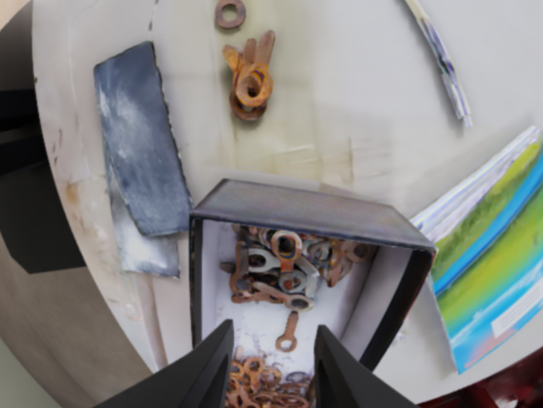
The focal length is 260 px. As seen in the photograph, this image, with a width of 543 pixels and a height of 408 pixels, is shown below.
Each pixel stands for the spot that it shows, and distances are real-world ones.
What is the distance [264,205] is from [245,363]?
17.5 centimetres

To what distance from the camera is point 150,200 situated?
6.88 inches

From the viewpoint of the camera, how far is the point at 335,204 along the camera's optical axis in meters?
0.15

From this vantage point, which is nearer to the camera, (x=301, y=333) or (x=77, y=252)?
(x=301, y=333)

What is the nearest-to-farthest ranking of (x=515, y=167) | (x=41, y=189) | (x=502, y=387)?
(x=515, y=167)
(x=41, y=189)
(x=502, y=387)

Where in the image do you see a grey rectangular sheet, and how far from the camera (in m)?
(166,257), 0.193 m

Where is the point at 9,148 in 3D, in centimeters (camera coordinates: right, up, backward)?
(-42.4, 10.4, -26.3)

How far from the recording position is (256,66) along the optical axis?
5.66 inches

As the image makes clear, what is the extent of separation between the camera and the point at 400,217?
0.490 ft

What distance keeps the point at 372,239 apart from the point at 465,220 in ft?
0.32

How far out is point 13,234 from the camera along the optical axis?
42.1cm

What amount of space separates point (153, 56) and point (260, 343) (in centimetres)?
24.7

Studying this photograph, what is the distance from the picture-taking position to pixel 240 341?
0.22 m

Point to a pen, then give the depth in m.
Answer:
[448, 68], 0.133 m

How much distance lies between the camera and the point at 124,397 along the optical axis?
39 millimetres

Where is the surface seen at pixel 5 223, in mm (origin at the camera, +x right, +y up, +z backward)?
(-677, -25, -412)

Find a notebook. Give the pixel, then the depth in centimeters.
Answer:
(494,247), 16.1 centimeters

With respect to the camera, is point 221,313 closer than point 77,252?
Yes

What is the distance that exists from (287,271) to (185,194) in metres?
0.09

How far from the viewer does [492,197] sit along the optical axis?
0.14m
